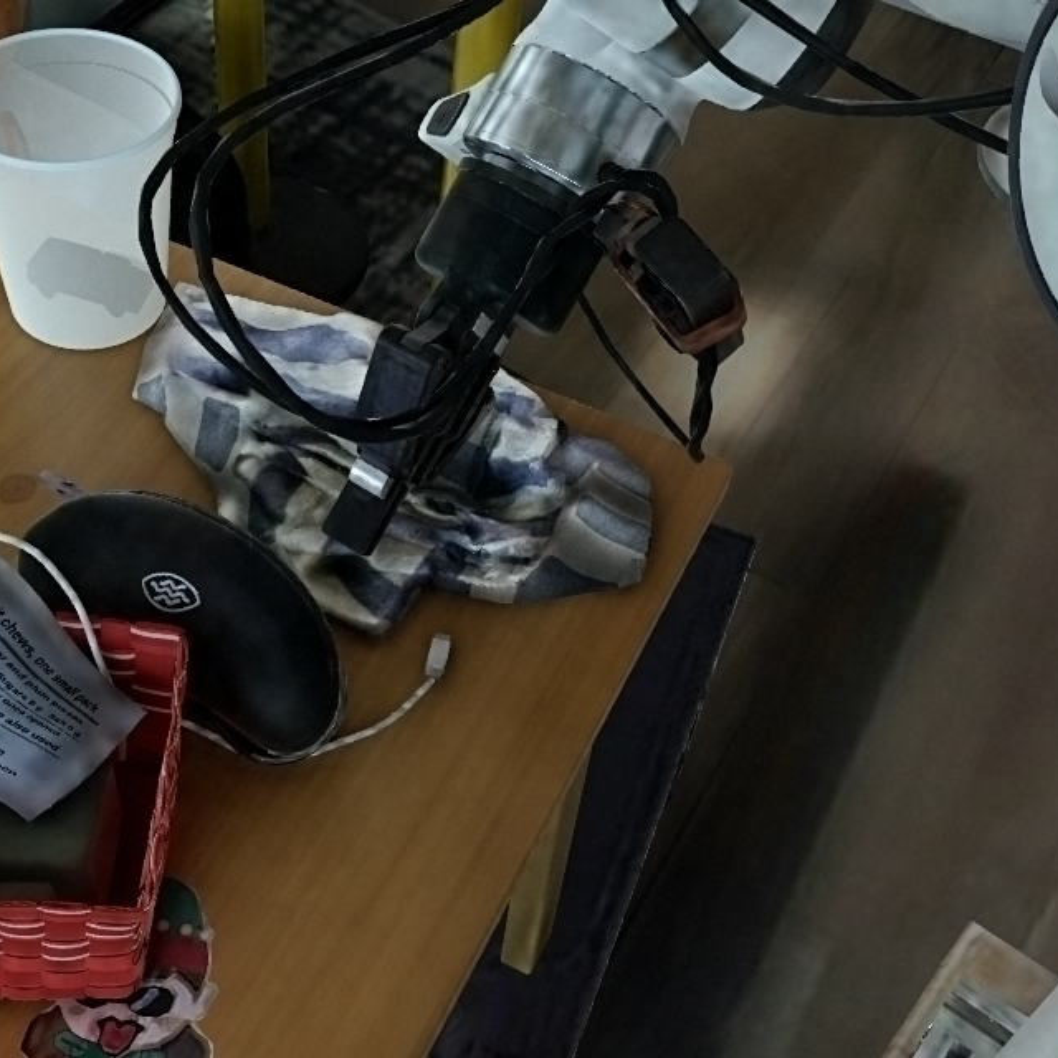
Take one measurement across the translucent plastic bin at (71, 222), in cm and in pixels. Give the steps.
True size ≈ 16.6 cm
Edge pixels: (62, 28), (62, 346)
Size in the image = 346 − 28 = 318 px
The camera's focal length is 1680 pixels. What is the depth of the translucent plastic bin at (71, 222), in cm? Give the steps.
Depth = focal length × true size / size in the image = 1680 × 16.6 / 318 = 87.7 cm
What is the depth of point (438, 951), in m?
0.70
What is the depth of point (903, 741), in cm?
193.0
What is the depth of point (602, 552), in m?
0.84
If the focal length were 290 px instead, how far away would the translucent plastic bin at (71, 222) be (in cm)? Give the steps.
Depth = focal length × true size / size in the image = 290 × 16.6 / 318 = 15.1 cm
